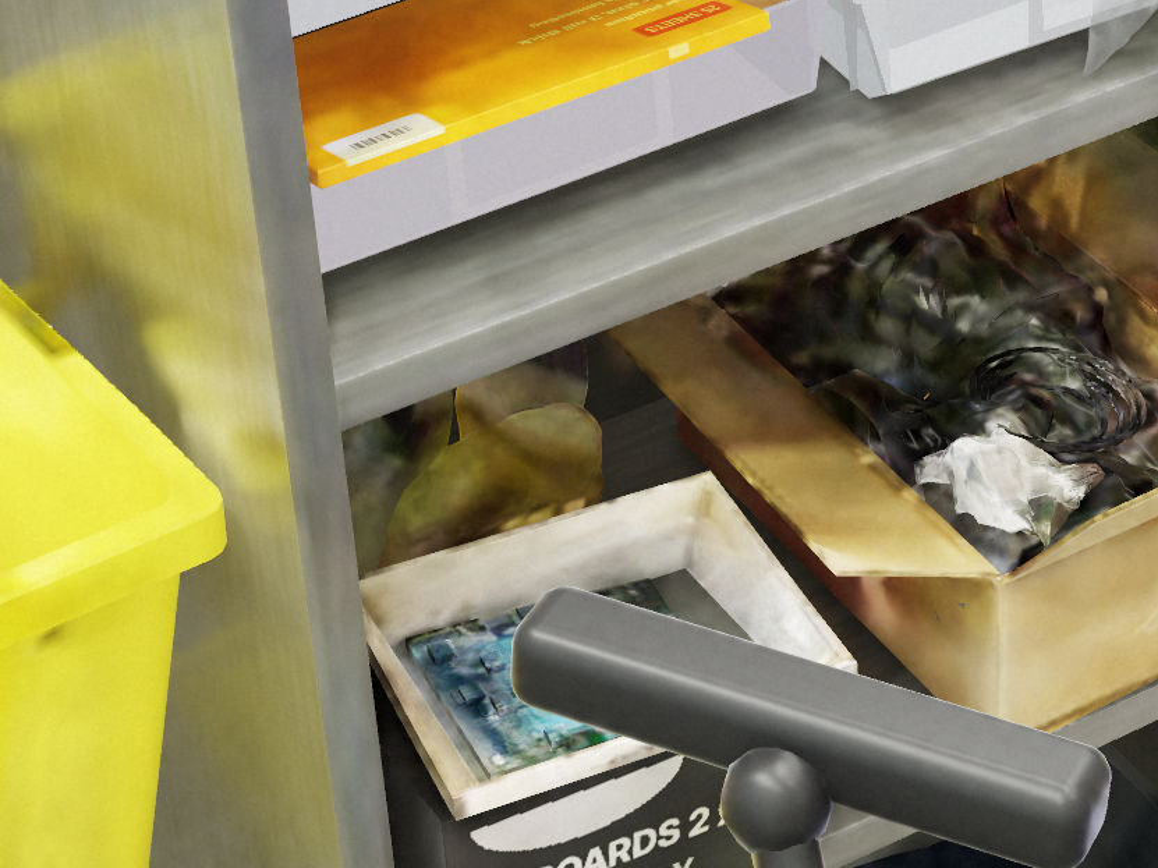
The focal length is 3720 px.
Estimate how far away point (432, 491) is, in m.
1.877
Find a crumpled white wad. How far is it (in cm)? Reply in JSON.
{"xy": [1033, 500], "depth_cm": 188.0}
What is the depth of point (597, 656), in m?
1.052
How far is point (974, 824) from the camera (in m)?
1.023
